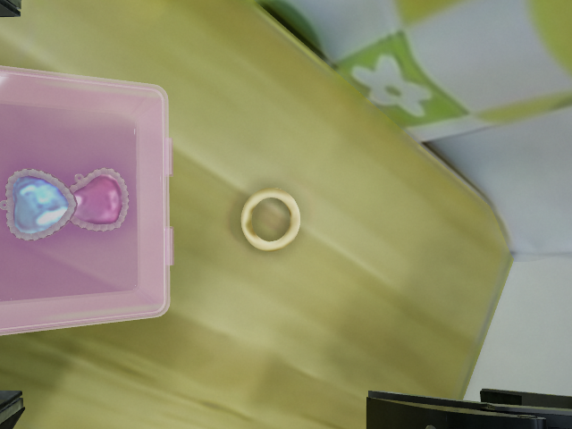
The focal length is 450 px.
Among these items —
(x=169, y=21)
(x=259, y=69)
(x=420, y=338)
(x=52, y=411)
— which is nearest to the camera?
(x=52, y=411)

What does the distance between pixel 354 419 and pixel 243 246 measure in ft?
0.49

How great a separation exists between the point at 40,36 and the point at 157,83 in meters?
0.06

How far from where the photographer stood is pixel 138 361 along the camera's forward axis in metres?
0.24

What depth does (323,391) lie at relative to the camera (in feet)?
0.99

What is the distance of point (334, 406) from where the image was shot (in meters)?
0.31

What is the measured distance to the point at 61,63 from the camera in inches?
8.84

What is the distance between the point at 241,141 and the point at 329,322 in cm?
13.2

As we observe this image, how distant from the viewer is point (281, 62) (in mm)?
285

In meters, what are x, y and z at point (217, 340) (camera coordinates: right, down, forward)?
(-0.040, 0.074, 0.266)

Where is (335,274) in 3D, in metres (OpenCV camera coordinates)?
(0.033, 0.041, 0.306)

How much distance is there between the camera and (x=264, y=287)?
0.919 feet

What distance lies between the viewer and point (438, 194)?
0.35 metres

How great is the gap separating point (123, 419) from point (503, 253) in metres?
0.32

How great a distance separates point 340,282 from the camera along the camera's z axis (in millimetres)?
308

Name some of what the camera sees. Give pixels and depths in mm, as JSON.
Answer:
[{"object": "cream ring", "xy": [254, 238], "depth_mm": 269}]

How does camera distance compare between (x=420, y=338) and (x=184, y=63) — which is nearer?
(x=184, y=63)
